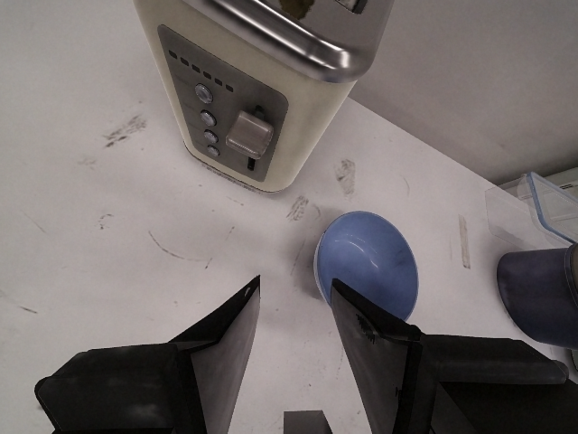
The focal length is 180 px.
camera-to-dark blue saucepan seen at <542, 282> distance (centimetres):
28.3
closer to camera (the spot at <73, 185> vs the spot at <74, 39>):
spot at <73, 185>
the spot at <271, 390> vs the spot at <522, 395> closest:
spot at <522, 395>
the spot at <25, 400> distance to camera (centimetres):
14.3
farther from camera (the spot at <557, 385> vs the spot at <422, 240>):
spot at <422, 240>
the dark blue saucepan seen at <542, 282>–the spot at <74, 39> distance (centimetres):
77.4
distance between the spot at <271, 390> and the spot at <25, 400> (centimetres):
20.1
